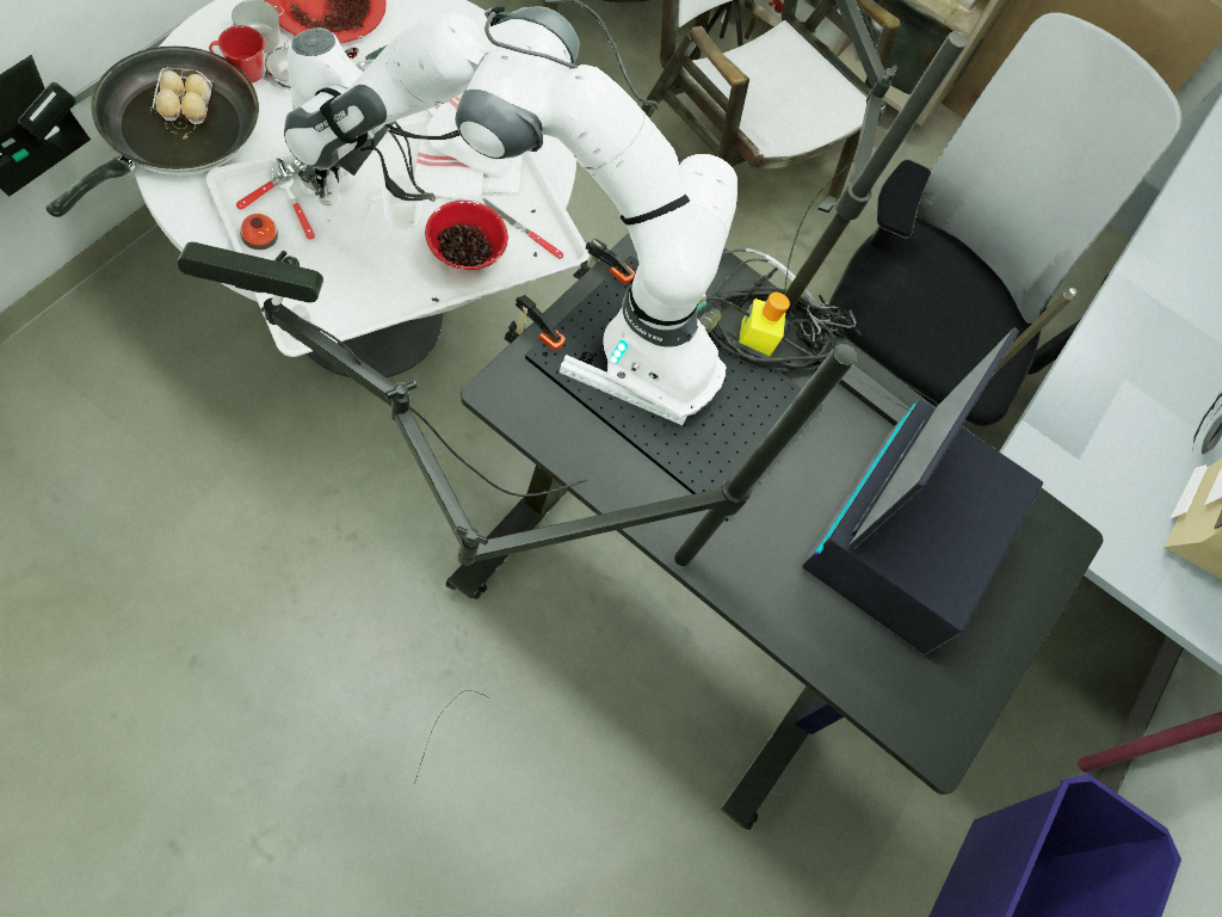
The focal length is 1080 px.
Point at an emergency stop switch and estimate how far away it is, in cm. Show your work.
Position in the image: (767, 321)
Opposite edges: (753, 348), (778, 292)
Apparent size = sqrt((778 - 753)**2 + (348 - 292)**2) = 61 px
True size ~ 11.2 cm
Depth = focal length * true size / apparent size = 1080 * 11.2 / 61 = 198.3 cm
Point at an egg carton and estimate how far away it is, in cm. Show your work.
Position in the image: (197, 93)
Opposite edges: (178, 117), (188, 69)
Apparent size = sqrt((188 - 178)**2 + (117 - 69)**2) = 49 px
True size ~ 10.0 cm
Depth = focal length * true size / apparent size = 1080 * 10.0 / 49 = 220.4 cm
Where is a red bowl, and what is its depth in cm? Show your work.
Position in the image: (471, 211)
Opposite edges: (424, 235), (508, 235)
Apparent size = 508 - 424 = 84 px
True size ~ 16.3 cm
Depth = focal length * true size / apparent size = 1080 * 16.3 / 84 = 209.6 cm
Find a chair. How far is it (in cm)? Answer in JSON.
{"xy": [813, 91], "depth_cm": 302.0}
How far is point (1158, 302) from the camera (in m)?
2.456
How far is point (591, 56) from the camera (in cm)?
344.8
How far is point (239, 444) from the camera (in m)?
2.683
